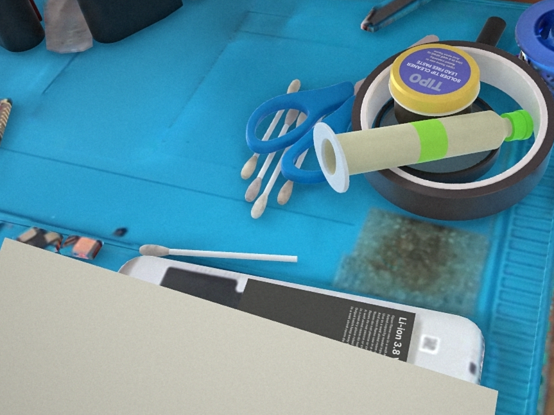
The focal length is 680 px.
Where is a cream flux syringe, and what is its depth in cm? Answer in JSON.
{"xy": [486, 136], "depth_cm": 30.0}
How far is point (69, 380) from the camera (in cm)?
11.8
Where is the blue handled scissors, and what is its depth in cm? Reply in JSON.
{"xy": [341, 101], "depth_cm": 34.4}
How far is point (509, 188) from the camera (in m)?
0.287
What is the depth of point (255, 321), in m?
0.110
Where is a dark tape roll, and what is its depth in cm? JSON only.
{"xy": [368, 100], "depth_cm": 32.1}
